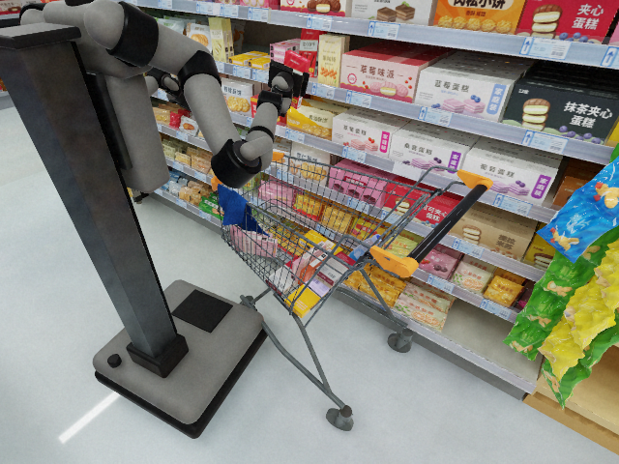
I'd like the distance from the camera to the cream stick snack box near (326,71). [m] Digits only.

1.20

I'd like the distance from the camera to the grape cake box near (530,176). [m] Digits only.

0.98

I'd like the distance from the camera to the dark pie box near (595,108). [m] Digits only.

0.83

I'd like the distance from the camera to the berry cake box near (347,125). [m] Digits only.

1.24

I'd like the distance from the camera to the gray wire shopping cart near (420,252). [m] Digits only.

0.72

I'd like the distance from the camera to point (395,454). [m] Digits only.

1.22

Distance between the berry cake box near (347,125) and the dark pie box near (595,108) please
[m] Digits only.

0.67

